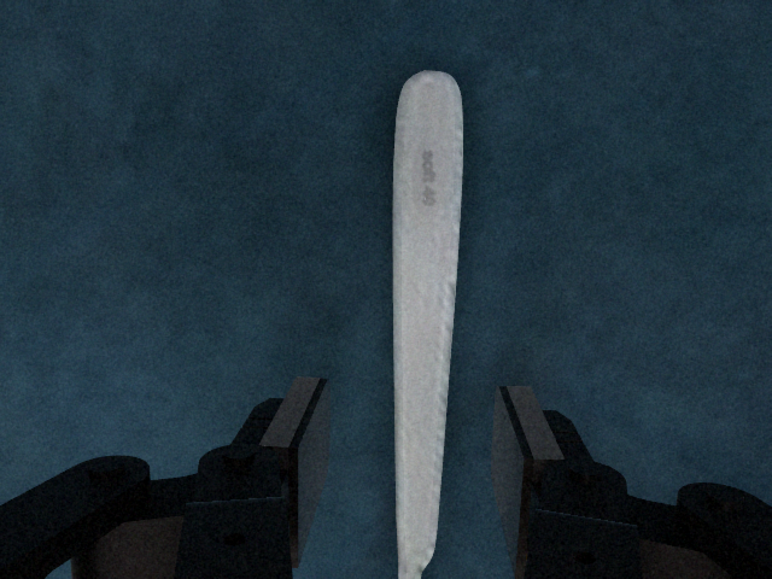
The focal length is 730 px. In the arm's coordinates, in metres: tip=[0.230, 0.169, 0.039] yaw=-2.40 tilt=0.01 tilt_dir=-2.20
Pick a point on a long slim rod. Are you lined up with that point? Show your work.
Long slim rod: pixel (423, 113)
Going straight down, the gripper lands at: (411, 401)
Offset right in the image ≈ 0.000 m
Offset up in the image ≈ 0.065 m
Image right, in the arm's axes = (cos(yaw), sin(yaw)) = (cos(-2.40), sin(-2.40)) = (-0.737, -0.675)
Image up, in the arm's axes = (-sin(yaw), cos(yaw)) = (0.675, -0.737)
Move = offset right * image right + offset up * image up = 0.000 * (-0.737, -0.675) + 0.065 * (0.675, -0.737) = (0.044, -0.048) m
Goal = tip + move = (0.230, 0.169) + (0.044, -0.048) = (0.274, 0.121) m
Distance to move = sqrt(0.044^2 + (-0.048)^2) = 0.065 m
Lined up (within 0.02 m)? 0.065 >= 0.02, so no
